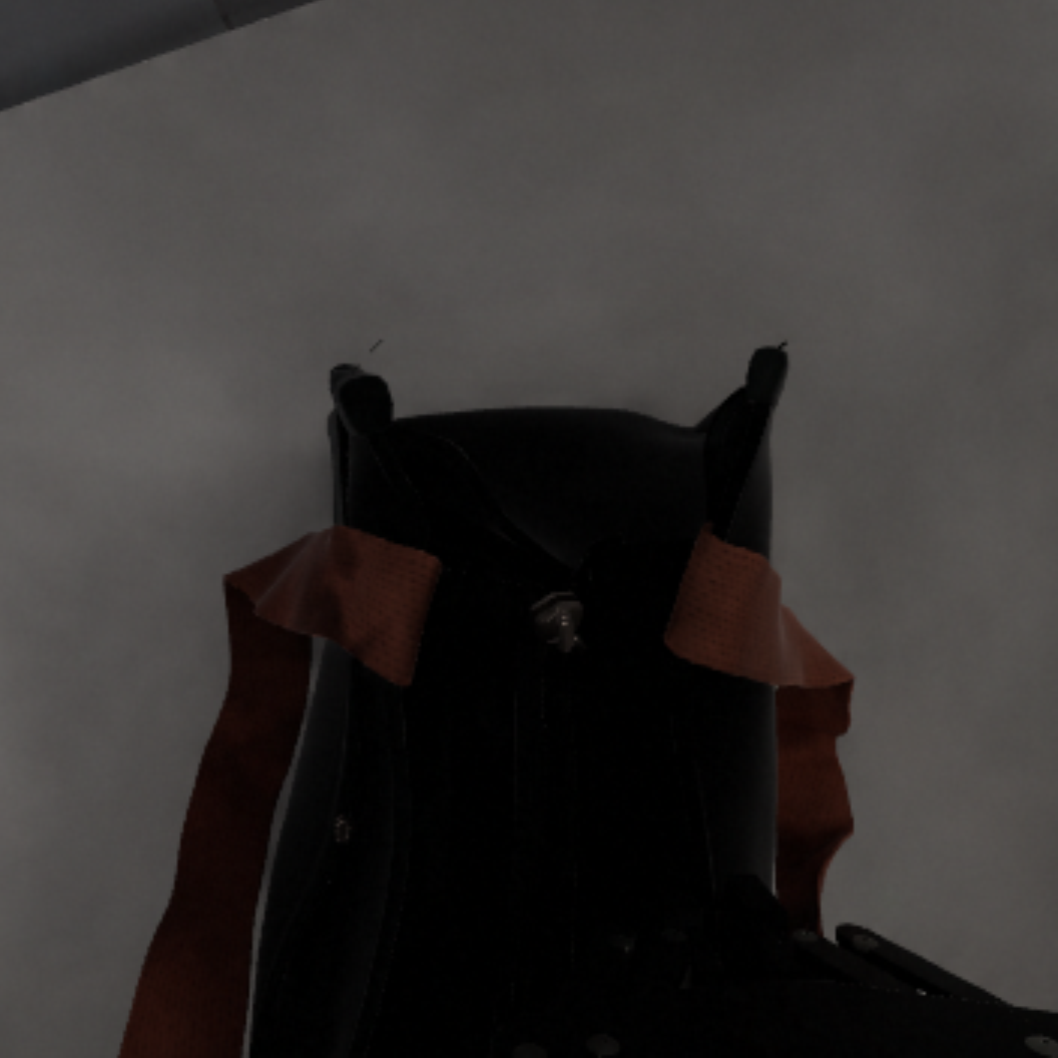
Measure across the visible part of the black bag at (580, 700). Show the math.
True size ≈ 20.0 cm
Opposite edges: (225, 700), (849, 700)
Size in the image = 849 - 225 = 624 px
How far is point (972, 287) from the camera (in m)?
0.38
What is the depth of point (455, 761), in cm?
18.0
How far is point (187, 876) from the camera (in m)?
0.21
